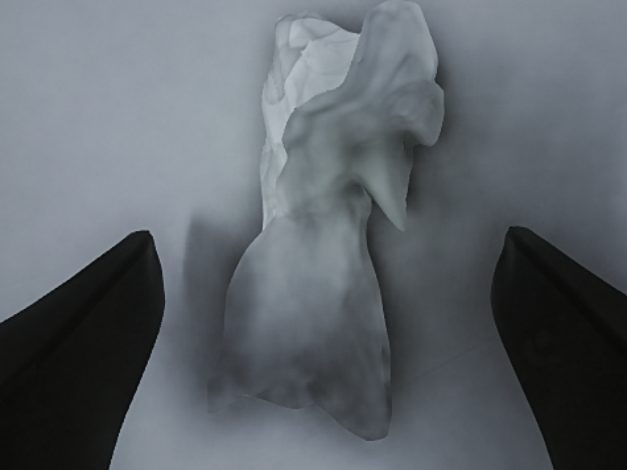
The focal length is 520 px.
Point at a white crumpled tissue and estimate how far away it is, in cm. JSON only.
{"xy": [329, 104], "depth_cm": 10.8}
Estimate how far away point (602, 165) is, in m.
0.14
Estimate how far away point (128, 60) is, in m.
0.14
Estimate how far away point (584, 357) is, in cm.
8.3
